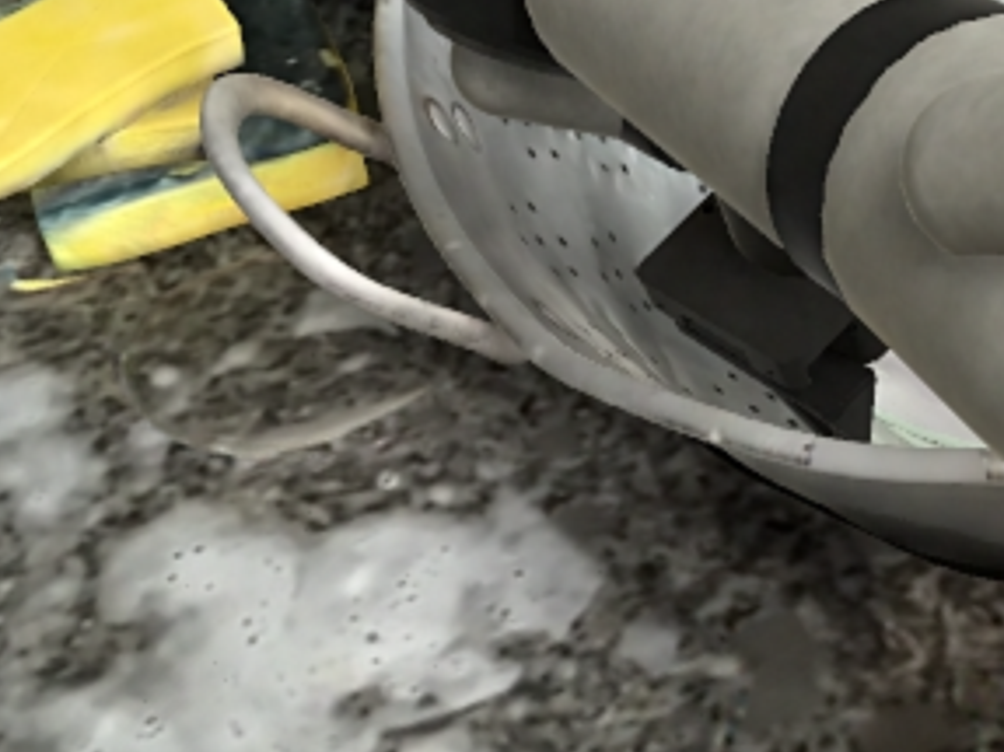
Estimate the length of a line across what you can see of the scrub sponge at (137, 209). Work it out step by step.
Real span: about 2.7 cm
Edge pixels: (130, 168), (146, 251)
Apparent span = sqrt((146 - 130)^2 + (251 - 168)^2) = 85 px
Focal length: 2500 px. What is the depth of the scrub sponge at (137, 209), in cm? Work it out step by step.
Depth = focal length * real span / apparent span = 2500 * 2.7 / 85 = 79.4 cm
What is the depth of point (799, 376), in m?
0.701
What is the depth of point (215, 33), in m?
0.795
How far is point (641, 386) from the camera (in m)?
0.681
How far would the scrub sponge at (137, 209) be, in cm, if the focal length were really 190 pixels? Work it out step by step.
Depth = focal length * real span / apparent span = 190 * 2.7 / 85 = 6.0 cm
